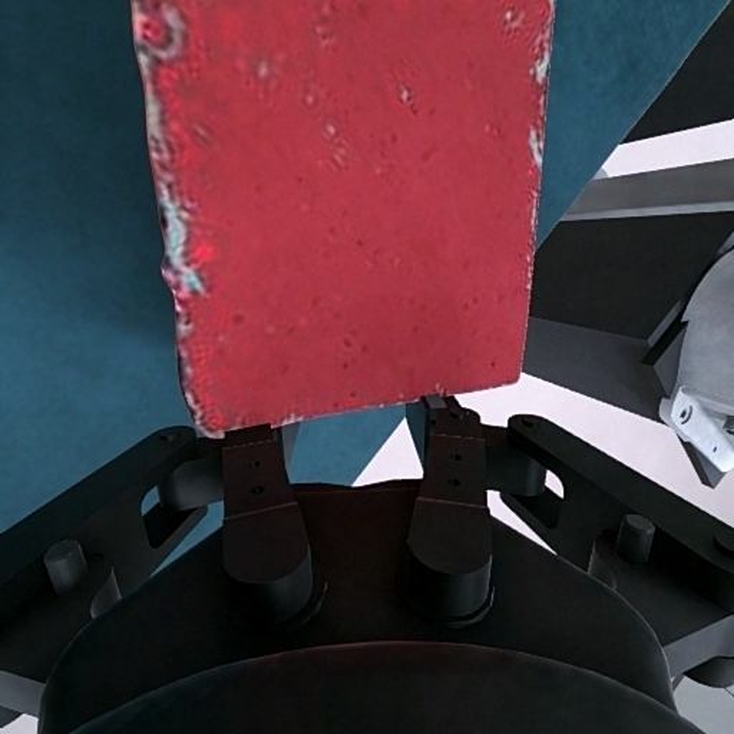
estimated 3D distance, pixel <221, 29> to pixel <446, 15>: 2.2 inches
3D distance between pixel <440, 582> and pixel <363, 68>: 4.3 inches
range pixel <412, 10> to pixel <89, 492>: 5.2 inches
